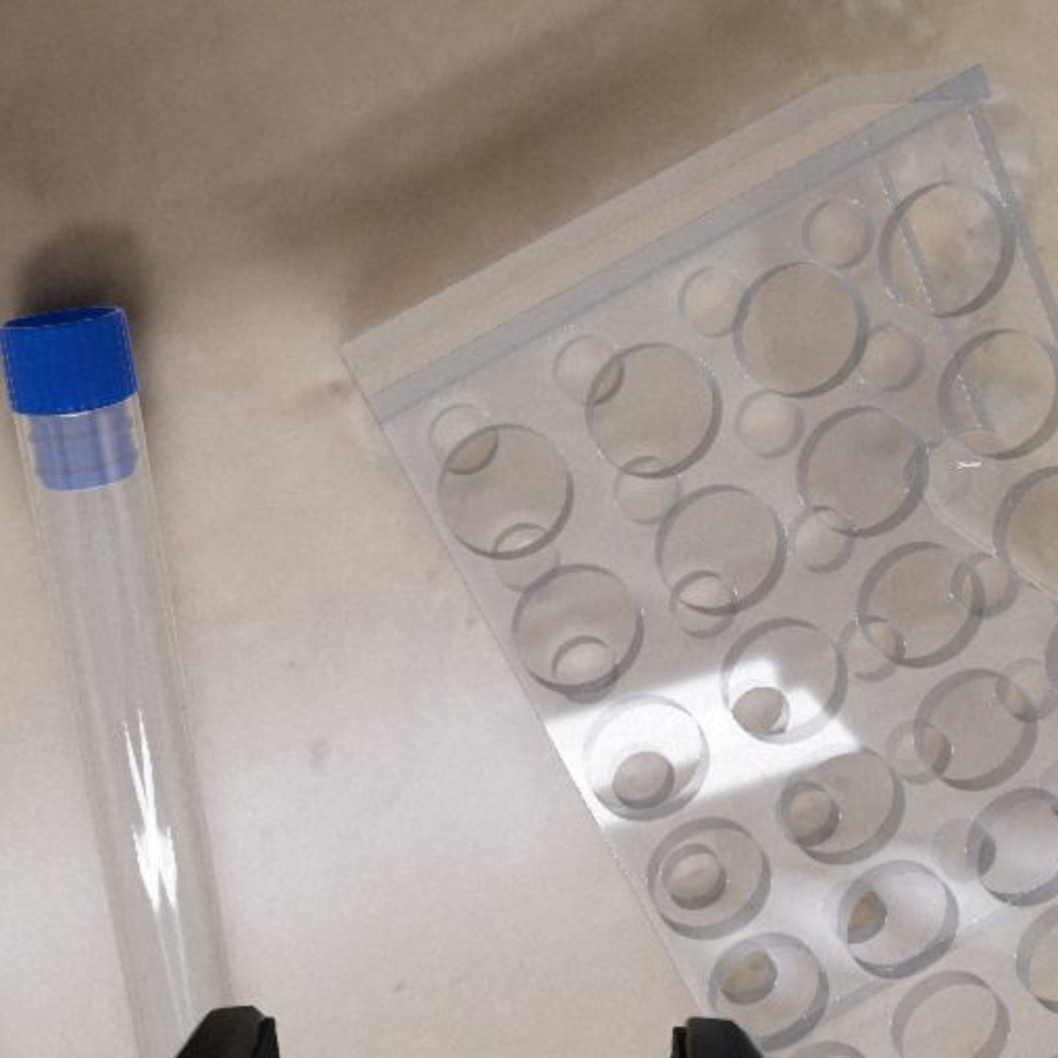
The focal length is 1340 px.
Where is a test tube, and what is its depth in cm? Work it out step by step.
Position in the image: (115, 525)
Edge pixels: (77, 737), (189, 719)
Span in the image = √((189 - 77)² + (737 - 719)²) = 113 px
True span ≈ 1.4 cm
Distance = focal length · true span / span in the image = 1340 · 1.4 / 113 = 16.6 cm
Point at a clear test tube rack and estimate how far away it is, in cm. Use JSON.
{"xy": [734, 350], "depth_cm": 15.0}
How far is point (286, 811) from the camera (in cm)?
19.1
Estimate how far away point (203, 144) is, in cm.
16.9
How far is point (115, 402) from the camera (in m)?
0.16
